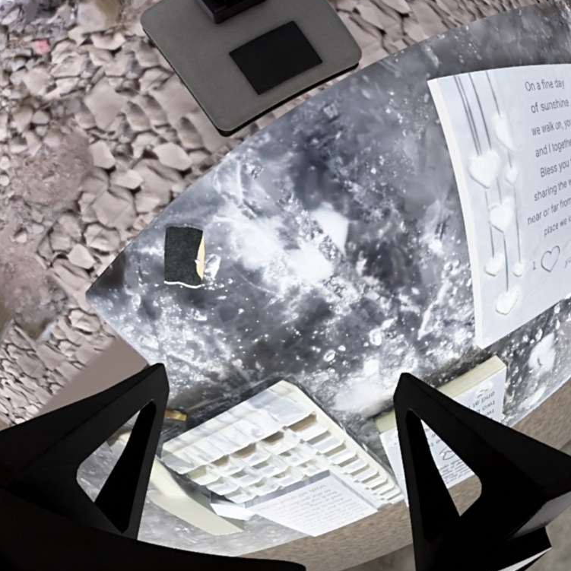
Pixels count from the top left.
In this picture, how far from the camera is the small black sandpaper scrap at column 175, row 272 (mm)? Roughly 207 mm from the viewpoint.
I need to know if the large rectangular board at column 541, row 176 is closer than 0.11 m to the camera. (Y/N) N
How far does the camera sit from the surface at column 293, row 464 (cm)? About 27.4 cm from the camera.
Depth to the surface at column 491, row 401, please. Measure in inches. It's 11.3 in away.
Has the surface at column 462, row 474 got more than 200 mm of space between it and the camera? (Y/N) Y
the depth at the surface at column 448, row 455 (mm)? Roughly 323 mm.
